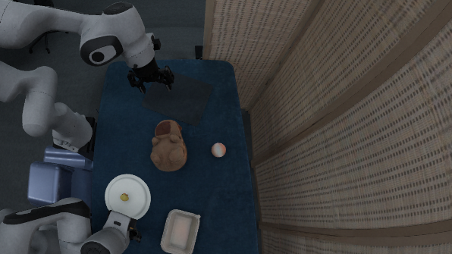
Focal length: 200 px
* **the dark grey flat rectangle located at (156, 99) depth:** 95.8 centimetres.
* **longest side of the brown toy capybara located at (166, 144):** 20.7 centimetres.
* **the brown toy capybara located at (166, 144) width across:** 12.8 centimetres.
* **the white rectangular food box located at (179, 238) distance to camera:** 69.4 centimetres.
